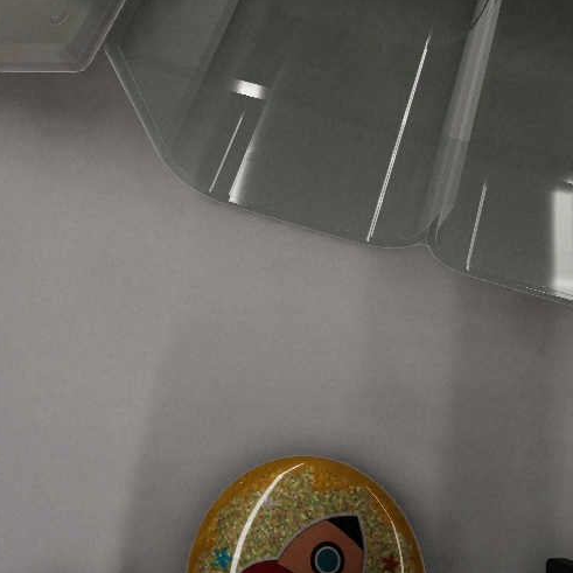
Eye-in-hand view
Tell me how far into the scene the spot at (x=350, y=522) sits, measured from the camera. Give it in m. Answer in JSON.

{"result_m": 0.084}

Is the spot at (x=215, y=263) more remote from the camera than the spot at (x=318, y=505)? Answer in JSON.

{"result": true}

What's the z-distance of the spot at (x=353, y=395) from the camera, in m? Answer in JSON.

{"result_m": 0.097}

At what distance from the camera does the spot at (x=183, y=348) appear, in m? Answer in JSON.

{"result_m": 0.100}

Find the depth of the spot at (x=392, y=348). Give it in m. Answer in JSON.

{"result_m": 0.100}

